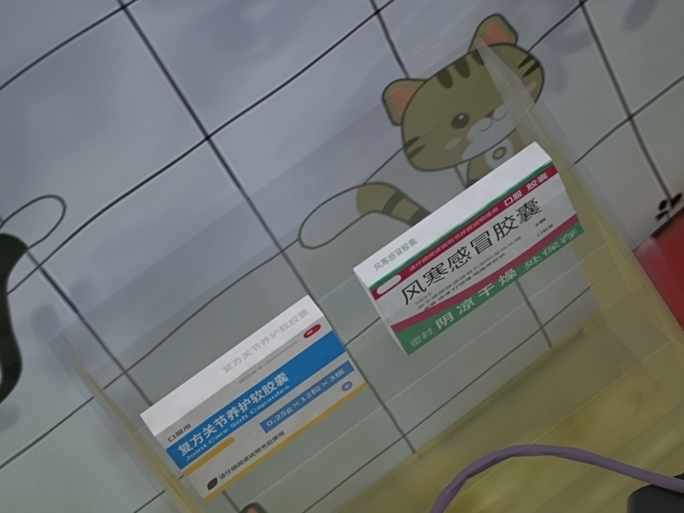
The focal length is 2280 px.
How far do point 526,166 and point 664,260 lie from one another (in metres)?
0.244

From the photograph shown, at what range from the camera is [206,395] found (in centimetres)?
132.4

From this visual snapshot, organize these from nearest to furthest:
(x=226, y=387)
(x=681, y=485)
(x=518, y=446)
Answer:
(x=681, y=485), (x=518, y=446), (x=226, y=387)

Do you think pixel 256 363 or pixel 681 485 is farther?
pixel 256 363

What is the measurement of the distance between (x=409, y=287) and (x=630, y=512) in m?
0.251

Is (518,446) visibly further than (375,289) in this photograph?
No

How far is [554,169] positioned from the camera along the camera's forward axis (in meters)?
1.352

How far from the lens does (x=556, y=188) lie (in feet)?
4.470

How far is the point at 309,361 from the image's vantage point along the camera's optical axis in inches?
53.08

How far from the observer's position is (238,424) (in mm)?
1351

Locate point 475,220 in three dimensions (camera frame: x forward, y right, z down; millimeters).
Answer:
(1345, 78, -21)

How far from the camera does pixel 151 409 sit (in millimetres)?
1332

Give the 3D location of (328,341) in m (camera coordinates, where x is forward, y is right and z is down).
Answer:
(1.346, -0.008, 0.050)

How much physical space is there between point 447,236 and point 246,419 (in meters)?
0.161

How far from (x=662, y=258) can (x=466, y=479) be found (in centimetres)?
36.9

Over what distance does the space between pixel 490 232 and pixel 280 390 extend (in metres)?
0.156

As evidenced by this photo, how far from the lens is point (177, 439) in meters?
1.332

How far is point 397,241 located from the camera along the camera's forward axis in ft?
4.425

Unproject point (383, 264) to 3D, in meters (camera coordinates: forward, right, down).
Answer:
(1.343, 0.024, 0.005)

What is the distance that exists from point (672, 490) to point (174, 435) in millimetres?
326

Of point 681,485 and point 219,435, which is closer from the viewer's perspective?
point 681,485

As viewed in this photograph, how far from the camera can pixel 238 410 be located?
1.343 metres

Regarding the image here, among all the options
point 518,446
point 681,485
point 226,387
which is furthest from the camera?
point 226,387
